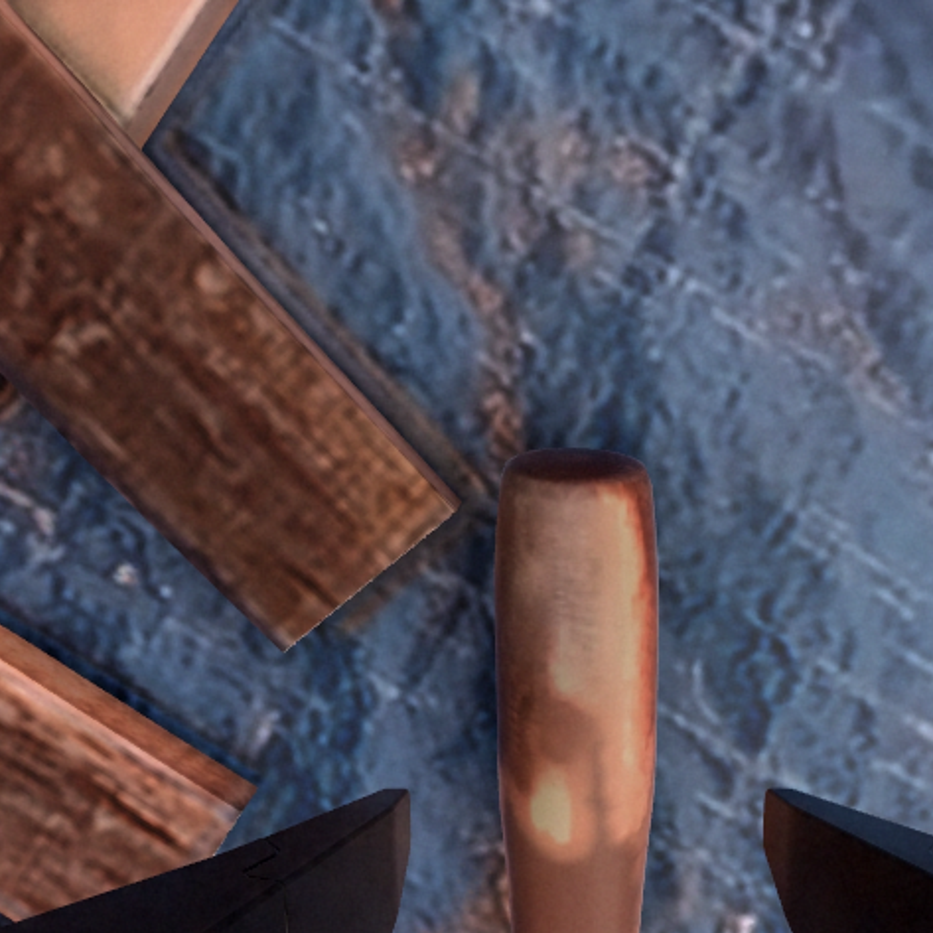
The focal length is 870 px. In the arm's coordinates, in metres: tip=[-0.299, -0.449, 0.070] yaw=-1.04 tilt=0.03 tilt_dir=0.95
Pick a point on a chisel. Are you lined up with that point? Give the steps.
Chisel: pixel (602, 728)
Where the gripper would land: (582, 742)
Gap right in the picture: about 0.004 m
Gap up in the picture: about 0.002 m
Picture right, in the arm's axes = (cos(yaw), sin(yaw)) = (cos(-1.04), sin(-1.04)) = (0.506, -0.862)
Picture up, in the arm's axes = (-sin(yaw), cos(yaw)) = (0.862, 0.506)
Move = gap right * picture right + gap up * picture up = 0.004 * (0.506, -0.862) + 0.002 * (0.862, 0.506) = (0.004, -0.002) m
New position = tip + move = (-0.299, -0.449) + (0.004, -0.002) = (-0.295, -0.451) m
Distance to move = sqrt(0.004^2 + (-0.002)^2) = 0.004 m
Lined up (within 0.02 m)? 0.004 < 0.02, so yes
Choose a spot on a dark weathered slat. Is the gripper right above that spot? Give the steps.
Dark weathered slat: pixel (0, 150)
Where the gripper would land: (582, 742)
Gap right in the picture: about -0.111 m
Gap up in the picture: about 0.111 m
Picture right, in the arm's axes = (cos(yaw), sin(yaw)) = (cos(-1.04), sin(-1.04)) = (0.506, -0.862)
Picture up, in the arm's axes = (-sin(yaw), cos(yaw)) = (0.862, 0.506)
Move = gap right * picture right + gap up * picture up = -0.111 * (0.506, -0.862) + 0.111 * (0.862, 0.506) = (0.040, 0.152) m
New position = tip + move = (-0.299, -0.449) + (0.040, 0.152) = (-0.259, -0.297) m
Distance to move = sqrt(0.040^2 + 0.152^2) = 0.157 m
Lined up (within 0.02 m)? 0.157 >= 0.02, so no
